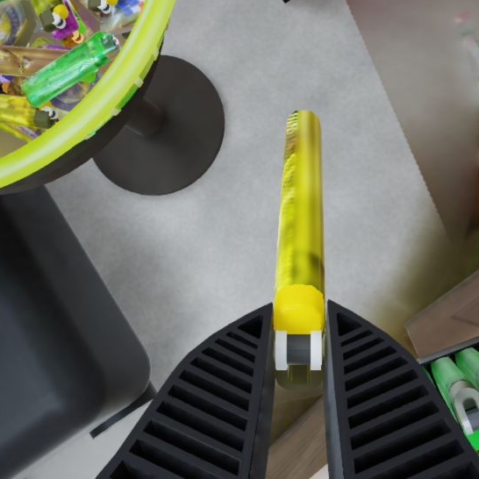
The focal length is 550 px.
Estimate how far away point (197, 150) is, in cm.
82.5
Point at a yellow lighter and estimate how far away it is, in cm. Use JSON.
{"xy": [297, 358], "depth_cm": 10.5}
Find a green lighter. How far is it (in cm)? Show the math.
Pixel: (68, 74)
Endpoints: (26, 97), (116, 38)
Size in pixels = sqrt((116 - 26)^2 + (97 - 38)^2) = 108 px
Physical size ≈ 7.8 cm
Distance from the camera = focal length * physical size / size in pixels = 550 * 7.8 / 108 = 39.7 cm
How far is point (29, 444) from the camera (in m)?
0.58
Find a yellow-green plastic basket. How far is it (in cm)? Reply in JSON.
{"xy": [153, 21], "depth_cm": 34.2}
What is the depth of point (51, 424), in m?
0.57
